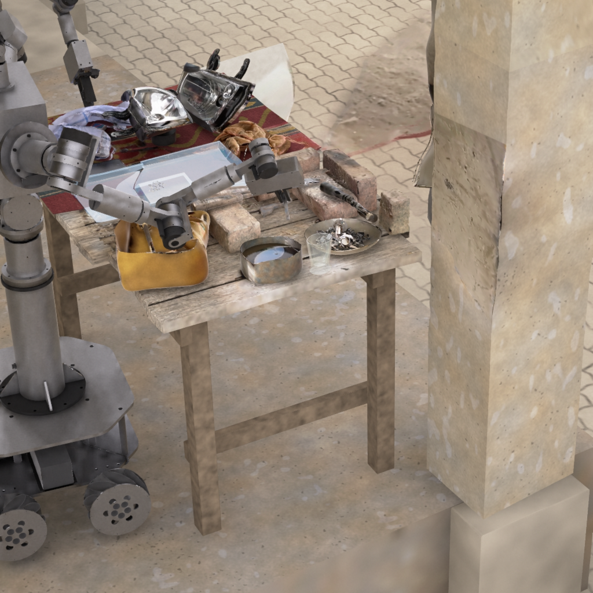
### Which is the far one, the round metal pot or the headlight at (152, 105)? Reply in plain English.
Of the two, the round metal pot and the headlight at (152, 105), the farther is the headlight.

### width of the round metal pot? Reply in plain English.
Side to side, the width of the round metal pot is about 0.16 m.

